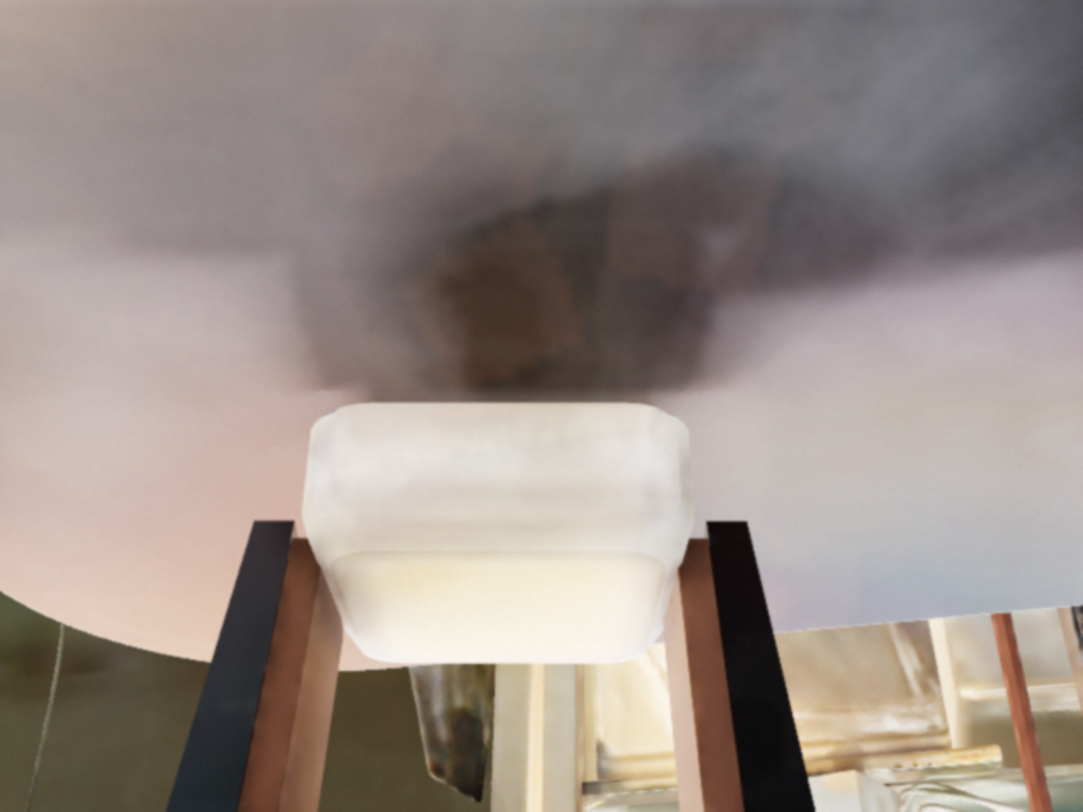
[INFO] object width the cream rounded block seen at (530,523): 0.032 m
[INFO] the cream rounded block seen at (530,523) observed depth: 0.098 m
